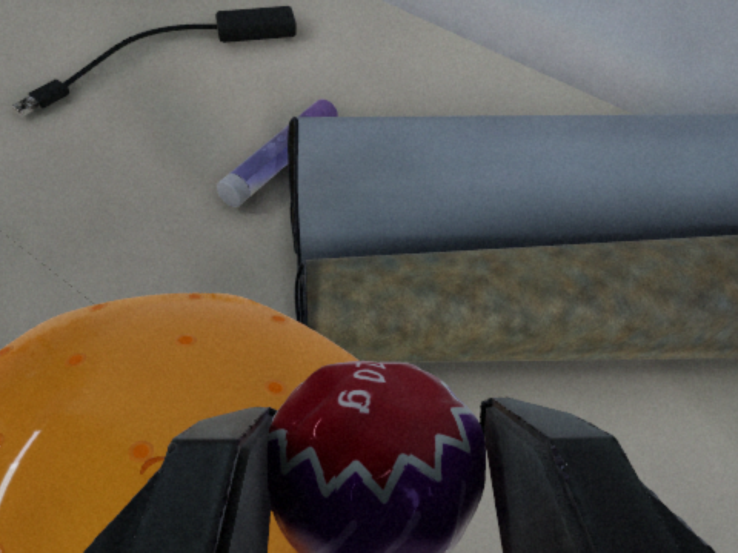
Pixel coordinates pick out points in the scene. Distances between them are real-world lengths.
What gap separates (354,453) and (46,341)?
172mm

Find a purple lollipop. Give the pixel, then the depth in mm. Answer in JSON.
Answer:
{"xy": [394, 420], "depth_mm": 92}

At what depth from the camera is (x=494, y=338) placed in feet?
1.495

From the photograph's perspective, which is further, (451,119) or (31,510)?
(451,119)

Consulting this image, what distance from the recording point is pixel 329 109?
0.611 metres

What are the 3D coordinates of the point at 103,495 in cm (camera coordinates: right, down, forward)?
(-6.2, 5.1, 19.1)

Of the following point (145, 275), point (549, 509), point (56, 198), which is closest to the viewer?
point (549, 509)

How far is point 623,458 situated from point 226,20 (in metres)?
0.665

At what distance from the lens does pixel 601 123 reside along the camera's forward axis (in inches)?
19.68

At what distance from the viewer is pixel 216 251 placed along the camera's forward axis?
0.538 meters

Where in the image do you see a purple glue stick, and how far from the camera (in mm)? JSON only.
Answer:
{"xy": [260, 165], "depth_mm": 565}

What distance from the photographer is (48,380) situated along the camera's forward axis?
0.712ft

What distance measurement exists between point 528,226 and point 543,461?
45.2 centimetres

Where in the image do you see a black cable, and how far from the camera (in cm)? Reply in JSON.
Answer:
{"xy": [28, 103], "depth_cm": 61.1}

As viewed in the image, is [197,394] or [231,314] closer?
[197,394]

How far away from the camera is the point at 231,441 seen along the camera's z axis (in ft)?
0.253

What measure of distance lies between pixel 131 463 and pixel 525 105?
1.743ft

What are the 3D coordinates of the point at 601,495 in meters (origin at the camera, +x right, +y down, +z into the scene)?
(0.020, 0.019, 0.070)

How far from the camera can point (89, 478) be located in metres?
0.193

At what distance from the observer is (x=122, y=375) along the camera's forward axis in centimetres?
21.5
